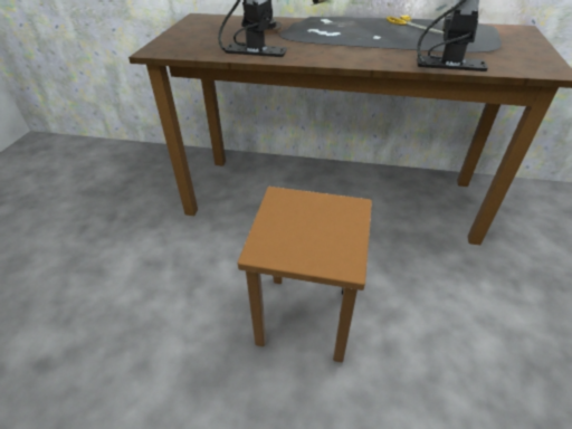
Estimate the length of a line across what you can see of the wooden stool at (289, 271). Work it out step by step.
Real size: about 31.8 cm
Edge pixels: (238, 264), (365, 282)
Size in the image = sqrt((365 - 238)^2 + (282 - 264)^2) = 128 px
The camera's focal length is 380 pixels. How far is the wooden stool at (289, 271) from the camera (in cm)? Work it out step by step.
Depth = focal length * real size / size in the image = 380 * 31.8 / 128 = 94.4 cm
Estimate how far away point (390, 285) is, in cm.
143.8
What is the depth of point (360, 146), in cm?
197.2
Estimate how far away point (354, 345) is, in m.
1.259
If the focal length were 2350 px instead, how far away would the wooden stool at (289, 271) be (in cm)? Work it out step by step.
Depth = focal length * real size / size in the image = 2350 * 31.8 / 128 = 583.8 cm
